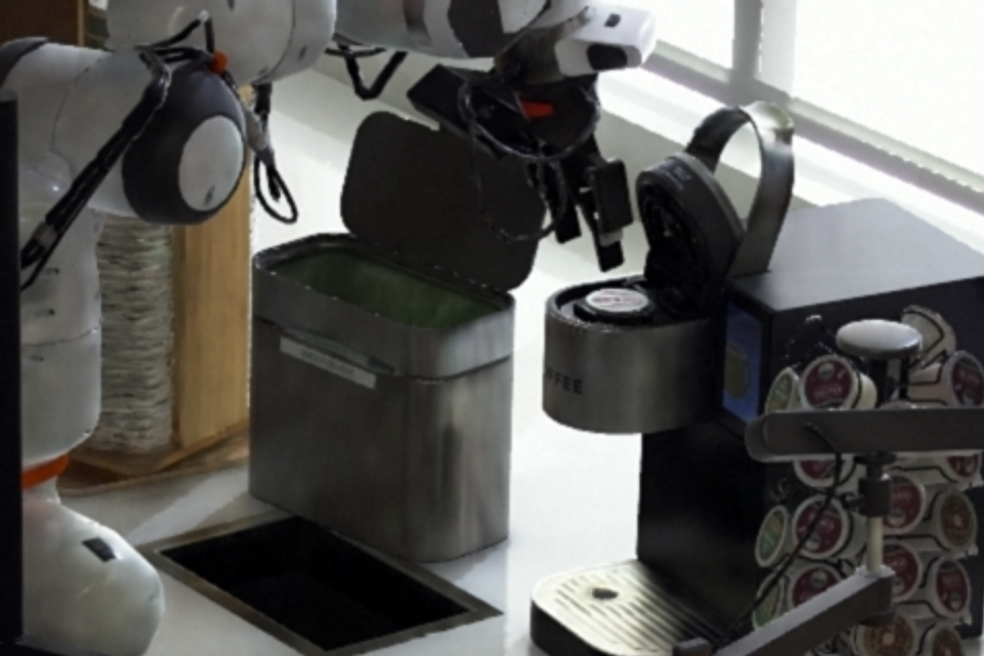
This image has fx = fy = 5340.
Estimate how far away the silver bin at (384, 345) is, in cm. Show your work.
True size ≈ 37.3 cm
Opposite edges: (365, 544), (408, 119)
Size in pixels = √((408 − 365)² + (544 − 119)²) = 427 px
Depth = focal length × true size ÷ size in pixels = 5340 × 37.3 ÷ 427 = 466.5 cm
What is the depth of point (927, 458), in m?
4.148
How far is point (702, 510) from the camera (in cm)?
438.7
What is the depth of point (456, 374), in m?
4.511
